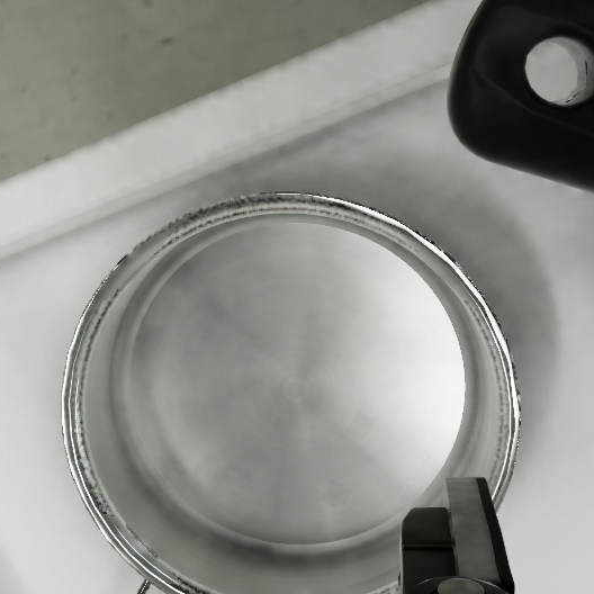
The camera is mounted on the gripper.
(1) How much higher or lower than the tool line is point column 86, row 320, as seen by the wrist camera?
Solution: 2.1 centimeters up
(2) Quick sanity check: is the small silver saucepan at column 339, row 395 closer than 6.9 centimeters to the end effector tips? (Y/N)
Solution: N
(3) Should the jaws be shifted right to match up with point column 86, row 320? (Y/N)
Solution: N
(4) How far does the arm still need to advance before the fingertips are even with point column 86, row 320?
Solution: 5.7 centimeters
